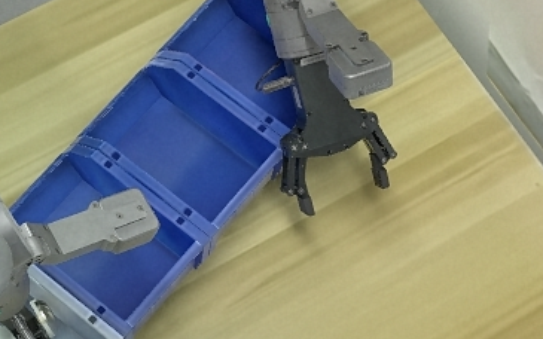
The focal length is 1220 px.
Input: How far from the camera would you say the blue bin at x=204, y=137 is?
Output: Somewhere near 124.6 centimeters.
Input: How far from the camera would you say the spot at pixel x=0, y=249 is?
Output: Somewhere near 80.3 centimeters.
Input: How far from the camera would you say the spot at pixel x=311, y=69 is?
Output: Somewhere near 110.4 centimeters.
Input: How far from the camera would you say the spot at pixel x=78, y=226 is?
Output: Somewhere near 95.2 centimeters.
Input: How far from the camera would you say the spot at pixel x=139, y=223 is?
Output: Somewhere near 97.8 centimeters.
Input: How far from the camera would you say the spot at pixel x=214, y=152 is?
Output: Somewhere near 124.0 centimeters.
